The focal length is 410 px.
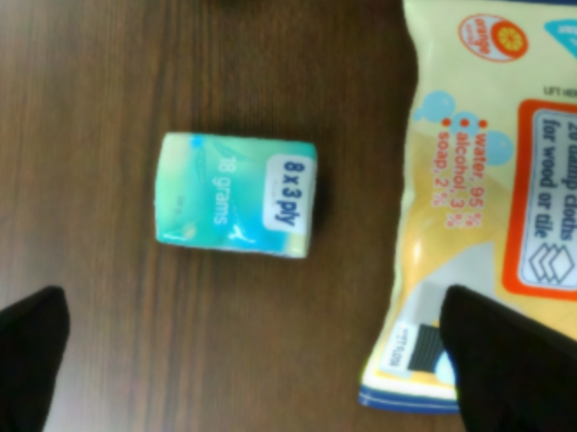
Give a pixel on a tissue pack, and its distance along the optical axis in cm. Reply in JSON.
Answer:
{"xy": [234, 189], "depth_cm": 18.3}

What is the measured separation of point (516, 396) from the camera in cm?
8.4

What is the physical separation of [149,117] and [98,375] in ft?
0.45

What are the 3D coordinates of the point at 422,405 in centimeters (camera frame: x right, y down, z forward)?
(5.9, 8.8, 21.7)

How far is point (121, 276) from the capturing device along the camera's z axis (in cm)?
20.4

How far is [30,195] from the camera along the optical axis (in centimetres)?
19.7

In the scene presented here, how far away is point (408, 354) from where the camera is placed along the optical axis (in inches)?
7.85

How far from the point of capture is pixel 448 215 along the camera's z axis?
187 millimetres

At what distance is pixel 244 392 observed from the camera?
0.21 meters

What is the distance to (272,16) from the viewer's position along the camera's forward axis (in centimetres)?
21.0

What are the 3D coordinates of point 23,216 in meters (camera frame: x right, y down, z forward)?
(-0.144, -0.001, 0.197)

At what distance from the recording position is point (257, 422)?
0.21 metres
